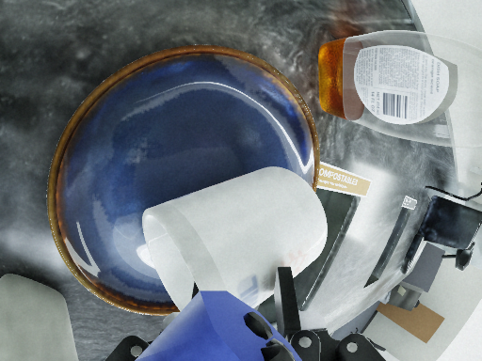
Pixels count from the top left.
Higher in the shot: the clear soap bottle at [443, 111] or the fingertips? In the shot, the clear soap bottle at [443, 111] appears higher than the fingertips.
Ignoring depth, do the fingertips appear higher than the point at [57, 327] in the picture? Yes.
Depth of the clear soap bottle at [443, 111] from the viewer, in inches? The depth is 5 inches.
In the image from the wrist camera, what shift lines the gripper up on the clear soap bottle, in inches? The offset is 6 inches to the right and 4 inches up.
